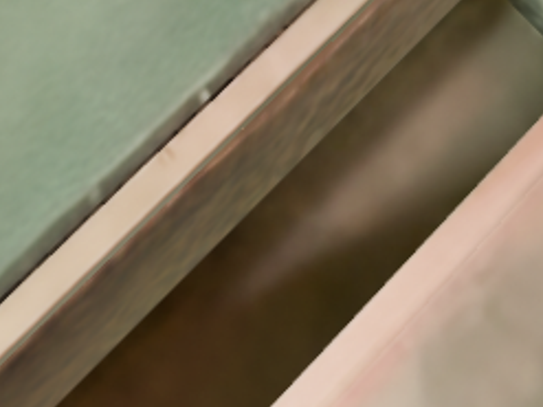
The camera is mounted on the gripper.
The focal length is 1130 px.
Point (x=431, y=89) closer than 400 millimeters to the lens?
Nope

between point (x=9, y=60) and point (x=203, y=280) which is further from camera
Point (x=203, y=280)

How far from the camera would you say point (x=335, y=190) is?
891 millimeters

Please tell me the depth of point (x=535, y=78) as seen from the camera.
925 millimeters

Quick one: depth of point (x=34, y=86)?
517 millimeters

Estimate the distance from the camera to point (x=218, y=31).
589 millimeters

Tell me how far it is between point (x=203, y=280) and point (x=218, y=31).
317 millimeters

